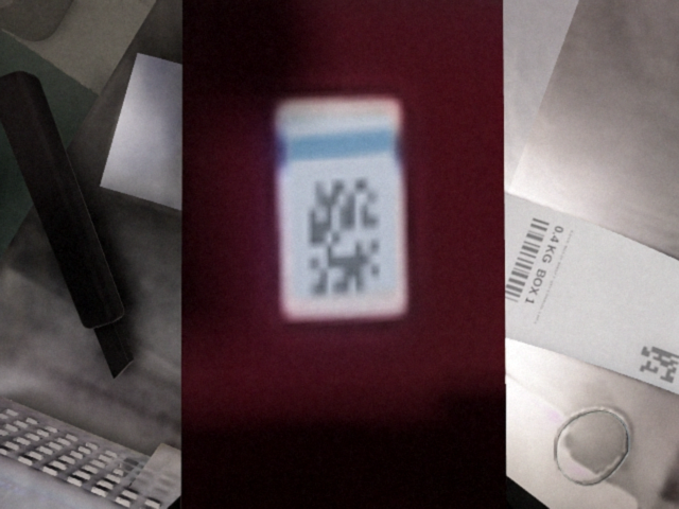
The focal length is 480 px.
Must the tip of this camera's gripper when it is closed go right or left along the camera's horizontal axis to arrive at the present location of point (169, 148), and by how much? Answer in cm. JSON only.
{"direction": "left", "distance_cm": 9.5}

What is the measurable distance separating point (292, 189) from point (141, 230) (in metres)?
0.224

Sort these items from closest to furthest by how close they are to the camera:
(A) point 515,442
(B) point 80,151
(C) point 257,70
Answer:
(C) point 257,70 → (B) point 80,151 → (A) point 515,442

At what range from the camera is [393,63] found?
7.9cm

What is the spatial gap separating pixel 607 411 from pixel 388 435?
26.8 centimetres

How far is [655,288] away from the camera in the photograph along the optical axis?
28.0 centimetres

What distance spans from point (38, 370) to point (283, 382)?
0.273 m

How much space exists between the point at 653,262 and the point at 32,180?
0.347 metres

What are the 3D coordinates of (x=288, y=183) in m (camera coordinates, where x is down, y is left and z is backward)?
(-0.012, 0.008, -0.079)

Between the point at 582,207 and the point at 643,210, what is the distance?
35 mm

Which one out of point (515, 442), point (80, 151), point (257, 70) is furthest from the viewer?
point (515, 442)

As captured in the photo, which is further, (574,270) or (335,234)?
(574,270)

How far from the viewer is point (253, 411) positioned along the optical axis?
79 mm

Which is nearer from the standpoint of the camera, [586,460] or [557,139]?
[557,139]

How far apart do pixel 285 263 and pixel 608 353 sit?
0.892 ft

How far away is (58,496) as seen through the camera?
17.9 cm

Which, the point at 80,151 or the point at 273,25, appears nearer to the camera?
the point at 273,25

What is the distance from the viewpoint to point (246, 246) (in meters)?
0.079

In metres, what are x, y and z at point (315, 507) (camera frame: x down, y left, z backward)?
(0.042, 0.004, -0.079)

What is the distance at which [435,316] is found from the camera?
8.0 cm

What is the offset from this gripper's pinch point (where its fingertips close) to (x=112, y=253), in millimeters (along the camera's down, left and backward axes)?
(-52, 132, -173)

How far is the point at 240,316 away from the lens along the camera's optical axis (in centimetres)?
7.9

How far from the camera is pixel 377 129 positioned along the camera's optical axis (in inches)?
3.12

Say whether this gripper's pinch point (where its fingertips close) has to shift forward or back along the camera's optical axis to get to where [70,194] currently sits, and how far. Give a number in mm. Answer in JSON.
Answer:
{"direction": "forward", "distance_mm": 154}

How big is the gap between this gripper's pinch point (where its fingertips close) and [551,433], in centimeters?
23.5

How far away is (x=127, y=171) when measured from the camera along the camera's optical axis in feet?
0.880

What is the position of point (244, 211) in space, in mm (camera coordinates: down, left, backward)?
(-7, 15, -79)
